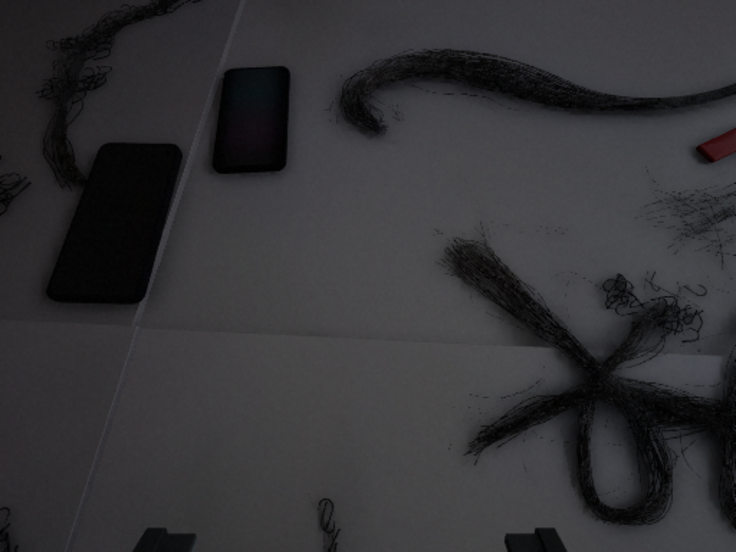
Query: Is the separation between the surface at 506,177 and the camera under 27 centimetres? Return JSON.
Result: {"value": false}
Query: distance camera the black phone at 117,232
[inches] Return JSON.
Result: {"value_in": 13.1}
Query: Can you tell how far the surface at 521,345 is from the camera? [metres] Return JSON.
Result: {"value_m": 0.307}
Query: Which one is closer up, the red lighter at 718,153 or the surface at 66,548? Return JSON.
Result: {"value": "surface at 66,548"}
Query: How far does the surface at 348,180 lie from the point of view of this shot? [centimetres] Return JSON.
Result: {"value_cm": 37.1}
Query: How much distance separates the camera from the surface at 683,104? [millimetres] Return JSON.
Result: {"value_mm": 390}
